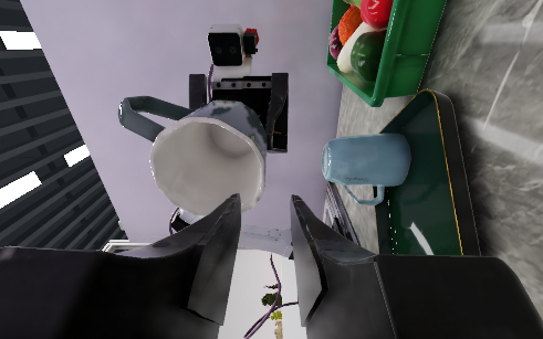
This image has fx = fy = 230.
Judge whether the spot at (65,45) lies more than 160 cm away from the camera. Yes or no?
No.

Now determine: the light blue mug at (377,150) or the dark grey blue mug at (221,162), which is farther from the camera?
light blue mug

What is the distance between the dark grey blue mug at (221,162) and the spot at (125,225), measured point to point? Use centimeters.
97

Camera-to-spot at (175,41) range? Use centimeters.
68

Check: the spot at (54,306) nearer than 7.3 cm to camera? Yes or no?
Yes.

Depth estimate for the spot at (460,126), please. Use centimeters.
25

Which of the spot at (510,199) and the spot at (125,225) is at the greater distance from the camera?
spot at (125,225)

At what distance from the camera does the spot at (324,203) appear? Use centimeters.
93

